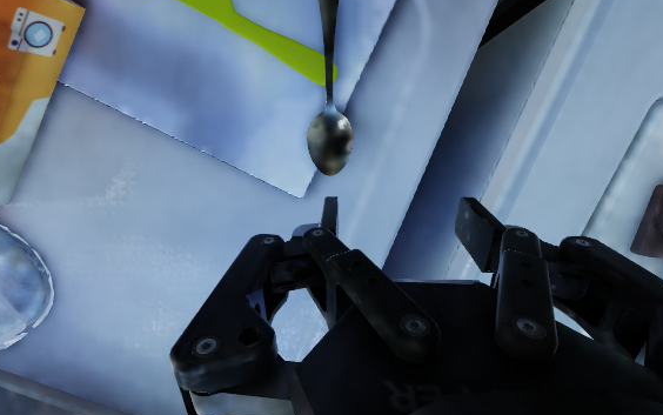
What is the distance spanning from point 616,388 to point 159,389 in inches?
14.05

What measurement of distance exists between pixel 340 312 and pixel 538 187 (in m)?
0.236

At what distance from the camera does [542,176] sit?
0.254 m

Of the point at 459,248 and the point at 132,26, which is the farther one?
the point at 459,248

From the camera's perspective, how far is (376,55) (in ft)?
0.794

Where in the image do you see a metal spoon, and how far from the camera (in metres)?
(336,147), 0.242 metres

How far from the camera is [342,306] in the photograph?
0.332 feet

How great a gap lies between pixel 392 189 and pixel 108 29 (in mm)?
258

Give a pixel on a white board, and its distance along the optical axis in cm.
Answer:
(233, 121), 24.6 cm

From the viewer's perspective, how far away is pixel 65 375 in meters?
0.298

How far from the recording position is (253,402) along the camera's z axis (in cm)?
7.1

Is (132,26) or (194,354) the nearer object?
(194,354)

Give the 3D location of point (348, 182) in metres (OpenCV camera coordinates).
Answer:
(0.014, -0.021, 0.260)

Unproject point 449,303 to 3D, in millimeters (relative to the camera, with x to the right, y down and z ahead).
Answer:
(34, 28, 88)

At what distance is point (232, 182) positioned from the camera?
262mm

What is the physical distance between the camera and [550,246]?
0.390ft

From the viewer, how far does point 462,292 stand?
9.3cm

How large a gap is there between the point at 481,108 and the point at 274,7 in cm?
25.1

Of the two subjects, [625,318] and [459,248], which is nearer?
[625,318]
